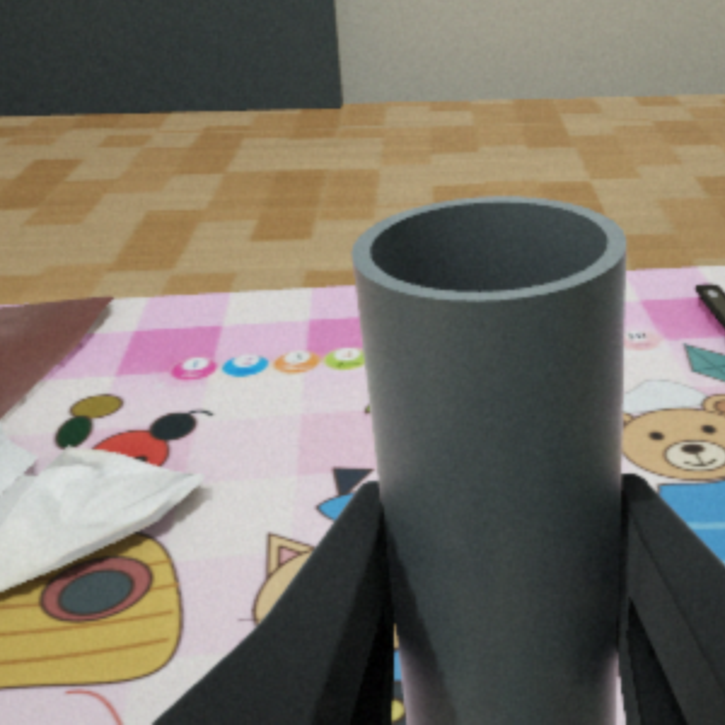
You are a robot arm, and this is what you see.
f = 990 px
Input: What is the lateral distance, with direction, from the gripper tips to the white crumpled tissue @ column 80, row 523? Answer in centimetres. Format: JSON Positive means right.
Output: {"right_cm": -12.3}
Input: how much further forward from fingertips to the white crumpled tissue
Answer in centimetres. Format: JSON
Output: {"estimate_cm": 13.4}
